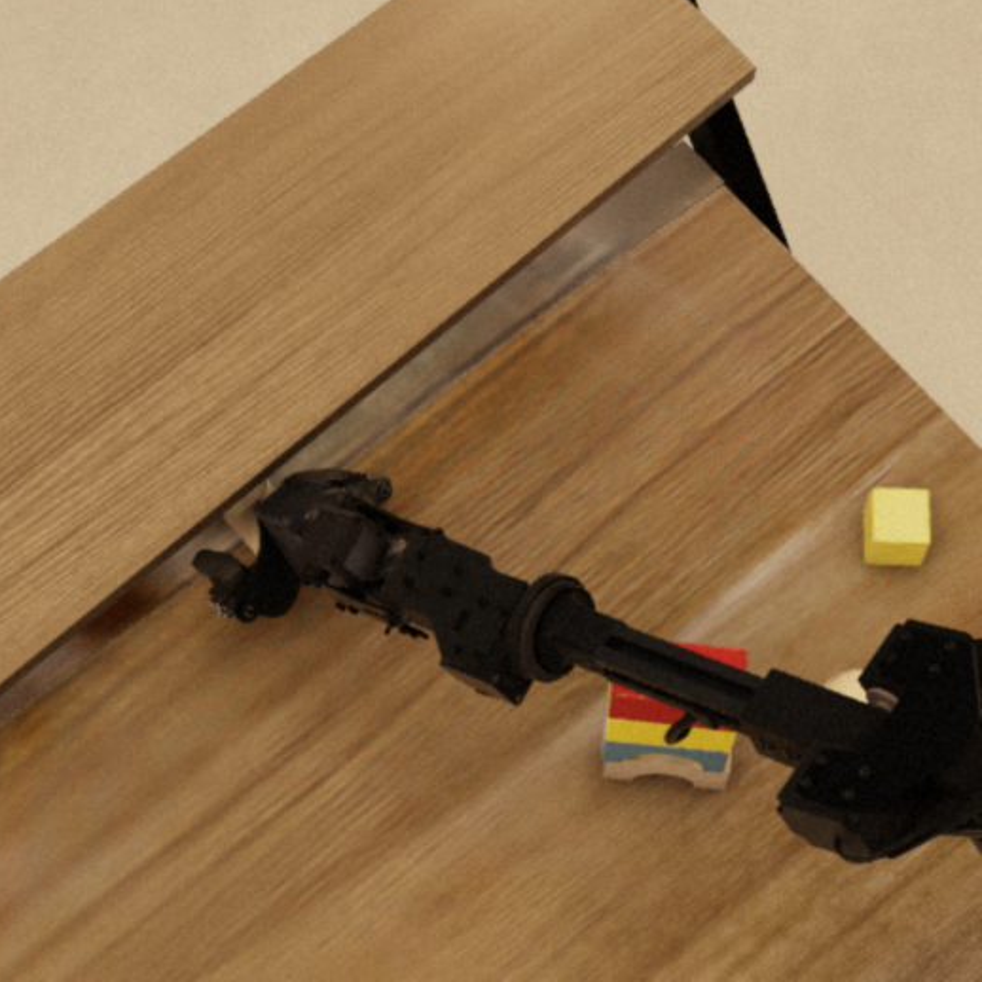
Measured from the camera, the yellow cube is 2.03 metres away.
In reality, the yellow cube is 0.03 metres wide.
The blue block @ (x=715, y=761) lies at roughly 1.95 metres from the camera.
